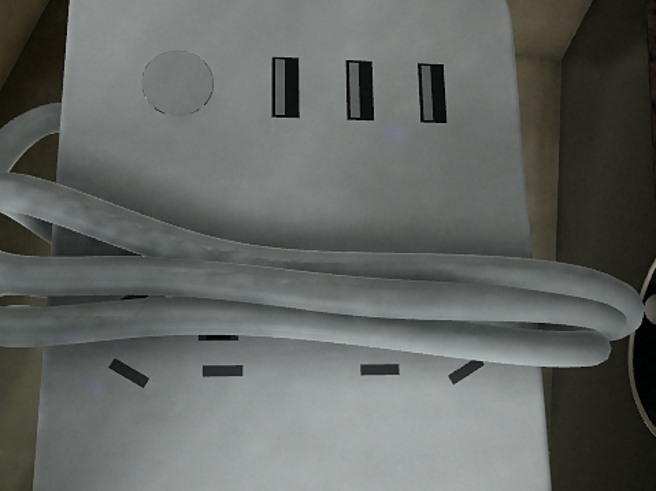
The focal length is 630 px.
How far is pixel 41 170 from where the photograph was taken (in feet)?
0.811

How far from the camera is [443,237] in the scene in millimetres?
114

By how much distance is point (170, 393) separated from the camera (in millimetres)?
102

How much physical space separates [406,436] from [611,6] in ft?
0.623

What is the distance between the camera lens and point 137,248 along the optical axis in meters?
0.098

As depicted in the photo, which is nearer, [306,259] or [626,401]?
[306,259]

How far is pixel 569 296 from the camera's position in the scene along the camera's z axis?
106 millimetres

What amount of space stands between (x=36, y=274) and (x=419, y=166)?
6.7 centimetres

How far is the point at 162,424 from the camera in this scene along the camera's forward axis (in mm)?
101

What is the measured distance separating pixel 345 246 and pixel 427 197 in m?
0.018

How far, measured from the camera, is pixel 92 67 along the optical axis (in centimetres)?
11.0

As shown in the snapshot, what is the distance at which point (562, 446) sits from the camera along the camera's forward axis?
0.199 m

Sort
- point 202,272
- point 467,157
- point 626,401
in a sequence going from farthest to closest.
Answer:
point 626,401, point 467,157, point 202,272

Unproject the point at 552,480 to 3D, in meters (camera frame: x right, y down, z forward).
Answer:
(0.069, 0.073, 0.202)

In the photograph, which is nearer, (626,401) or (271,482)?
(271,482)

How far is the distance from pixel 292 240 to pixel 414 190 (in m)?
0.024

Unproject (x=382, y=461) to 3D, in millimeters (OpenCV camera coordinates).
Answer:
(9, 35, 105)
